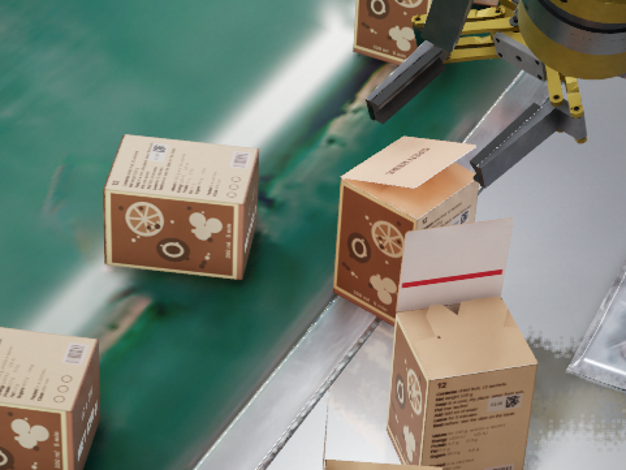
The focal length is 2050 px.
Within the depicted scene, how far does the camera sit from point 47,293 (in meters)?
1.505

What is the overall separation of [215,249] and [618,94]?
436 millimetres

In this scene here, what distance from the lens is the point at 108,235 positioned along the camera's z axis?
151.4 centimetres

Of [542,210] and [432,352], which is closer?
[432,352]

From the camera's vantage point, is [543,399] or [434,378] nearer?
[434,378]

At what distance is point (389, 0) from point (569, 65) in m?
0.720

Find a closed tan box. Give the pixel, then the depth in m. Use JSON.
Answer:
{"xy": [152, 189], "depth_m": 1.492}

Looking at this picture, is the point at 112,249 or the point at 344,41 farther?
the point at 344,41

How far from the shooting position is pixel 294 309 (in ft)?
4.923

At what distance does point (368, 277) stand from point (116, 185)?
0.195 m

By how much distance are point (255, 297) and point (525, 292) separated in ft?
0.659

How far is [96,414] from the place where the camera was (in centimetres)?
137.9

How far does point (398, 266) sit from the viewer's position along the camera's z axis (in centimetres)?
145.4

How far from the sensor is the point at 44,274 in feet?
4.999

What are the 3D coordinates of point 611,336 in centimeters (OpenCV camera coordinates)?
(21.5, 7.3, 148.0)

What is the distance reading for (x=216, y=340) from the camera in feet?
4.819

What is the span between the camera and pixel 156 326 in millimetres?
1480

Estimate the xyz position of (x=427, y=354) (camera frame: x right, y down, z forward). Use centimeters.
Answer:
(7.3, 7.6, 130.0)
